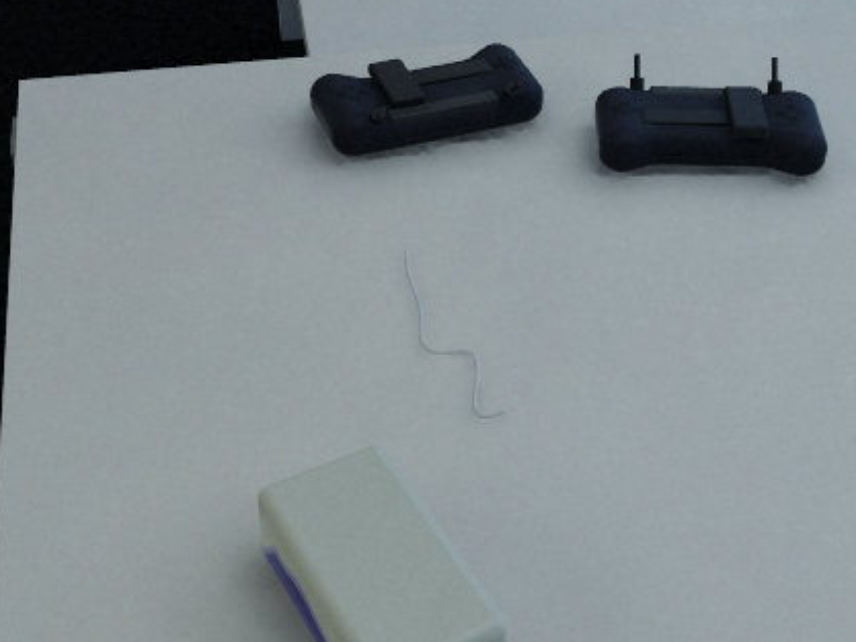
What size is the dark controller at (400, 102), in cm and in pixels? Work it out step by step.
Real size ~ 17.4 cm
Opposite edges: (318, 119), (533, 76)
Apparent size = sqrt((533 - 318)**2 + (119 - 76)**2) = 219 px
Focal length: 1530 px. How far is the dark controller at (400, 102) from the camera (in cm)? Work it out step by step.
Depth = focal length * real size / apparent size = 1530 * 17.4 / 219 = 121.6 cm
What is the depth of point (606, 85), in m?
1.276
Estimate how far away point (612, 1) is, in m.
1.410
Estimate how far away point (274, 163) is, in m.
1.171
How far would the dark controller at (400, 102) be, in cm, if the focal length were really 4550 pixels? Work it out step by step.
Depth = focal length * real size / apparent size = 4550 * 17.4 / 219 = 361.5 cm
